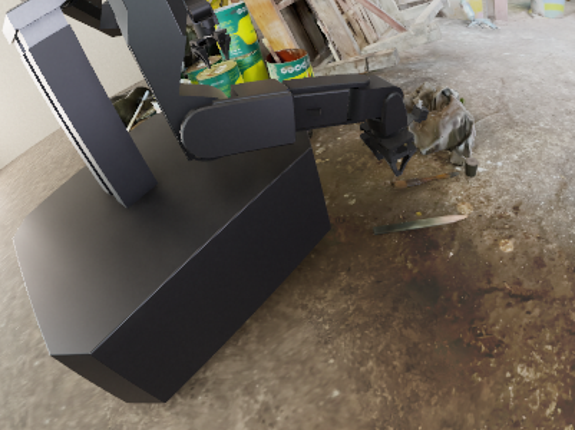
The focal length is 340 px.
### What is the distance between the camera and the pointed flat strip near (420, 224)? (in inches)
27.8 inches.

### Depth-wise, the spot at (72, 274) or the spot at (382, 129): which comes first?
The spot at (72, 274).

### Which is nearer to the camera, would you say: the spot at (529, 125) or the spot at (83, 244)?
The spot at (83, 244).

### The spot at (225, 48) vs the spot at (395, 310), which is nearer the lens?
The spot at (395, 310).

